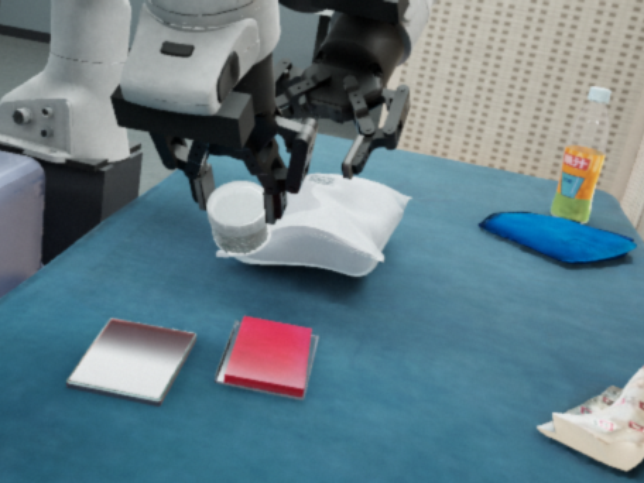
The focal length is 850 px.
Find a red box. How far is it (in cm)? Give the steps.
Position in the image: (291, 349)
Opposite edges: (224, 348), (311, 365)
Apparent size = sqrt((311 - 224)^2 + (365 - 348)^2) = 89 px
Actual size ≈ 7.9 cm
Depth = focal length * actual size / apparent size = 850 * 7.9 / 89 = 75.4 cm
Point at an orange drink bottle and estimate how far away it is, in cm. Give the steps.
Position in the image: (575, 198)
Opposite edges: (563, 155), (601, 165)
Apparent size = sqrt((601 - 563)^2 + (165 - 155)^2) = 39 px
Actual size ≈ 5.7 cm
Depth = focal length * actual size / apparent size = 850 * 5.7 / 39 = 124.2 cm
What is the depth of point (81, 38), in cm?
117.1
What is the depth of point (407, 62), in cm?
195.6
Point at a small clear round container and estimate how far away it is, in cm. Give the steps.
Position in the image: (243, 245)
Opposite edges: (214, 242), (269, 238)
Apparent size = sqrt((269 - 214)^2 + (242 - 238)^2) = 55 px
Actual size ≈ 4.7 cm
Depth = focal length * actual size / apparent size = 850 * 4.7 / 55 = 72.6 cm
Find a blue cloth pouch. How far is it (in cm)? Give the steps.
Position in the image: (541, 233)
Opposite edges: (487, 216), (621, 257)
Apparent size = sqrt((621 - 487)^2 + (257 - 216)^2) = 140 px
Actual size ≈ 19.1 cm
Depth = focal length * actual size / apparent size = 850 * 19.1 / 140 = 116.0 cm
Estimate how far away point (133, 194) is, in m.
1.34
